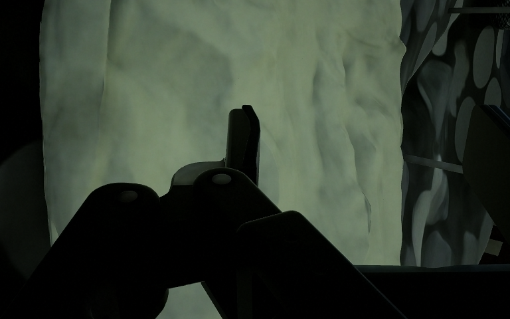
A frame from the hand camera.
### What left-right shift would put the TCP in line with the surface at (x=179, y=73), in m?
Something like 0.061 metres left.

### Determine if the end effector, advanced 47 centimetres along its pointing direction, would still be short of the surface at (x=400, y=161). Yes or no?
No.

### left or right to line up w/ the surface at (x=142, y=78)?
Left, judging by the image.

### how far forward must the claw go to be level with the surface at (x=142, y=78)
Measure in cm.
I'd say 7.2 centimetres.

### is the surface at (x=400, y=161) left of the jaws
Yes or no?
No.

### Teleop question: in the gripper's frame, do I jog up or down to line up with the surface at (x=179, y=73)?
Go down.

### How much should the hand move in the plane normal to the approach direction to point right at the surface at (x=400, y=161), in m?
The gripper should go 0.073 metres right and 0.120 metres down.

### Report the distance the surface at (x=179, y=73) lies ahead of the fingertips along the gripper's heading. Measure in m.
0.079 metres or so.

